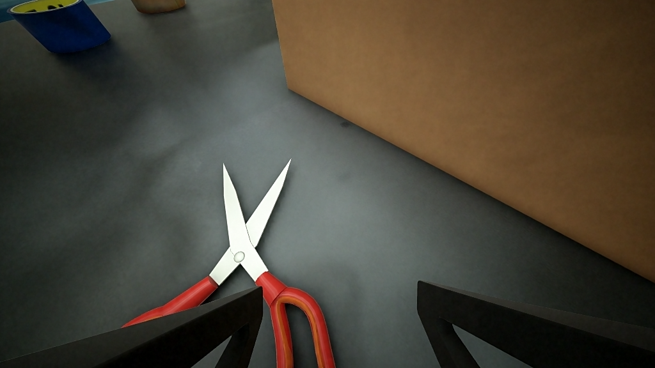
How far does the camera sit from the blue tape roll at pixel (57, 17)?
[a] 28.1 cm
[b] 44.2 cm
[a]
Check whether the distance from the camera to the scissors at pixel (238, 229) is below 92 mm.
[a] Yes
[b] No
[b]
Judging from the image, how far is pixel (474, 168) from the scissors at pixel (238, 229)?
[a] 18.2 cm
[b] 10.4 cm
[a]
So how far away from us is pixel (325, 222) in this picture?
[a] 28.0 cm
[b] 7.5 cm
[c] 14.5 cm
[c]
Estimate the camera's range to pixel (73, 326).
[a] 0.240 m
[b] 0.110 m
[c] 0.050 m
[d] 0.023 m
[b]
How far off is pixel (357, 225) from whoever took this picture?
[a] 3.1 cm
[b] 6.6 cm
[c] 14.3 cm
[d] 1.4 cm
[c]
